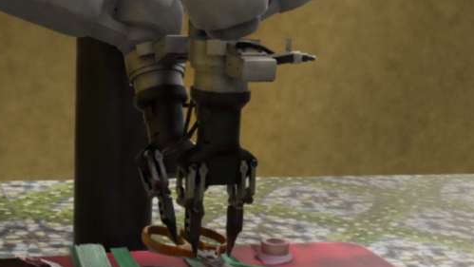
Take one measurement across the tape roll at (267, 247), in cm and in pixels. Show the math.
Actual size ~ 4.1 cm
Edges: (261, 247), (289, 247)
Apparent size = 289 - 261 = 28 px
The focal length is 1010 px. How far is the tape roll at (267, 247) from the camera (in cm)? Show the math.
Depth = focal length * actual size / apparent size = 1010 * 4.1 / 28 = 147.9 cm
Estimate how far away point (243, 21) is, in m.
1.08
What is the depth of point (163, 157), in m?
1.26
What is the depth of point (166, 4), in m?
1.28
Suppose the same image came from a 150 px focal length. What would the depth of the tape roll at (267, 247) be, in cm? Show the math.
Depth = focal length * actual size / apparent size = 150 * 4.1 / 28 = 22.0 cm
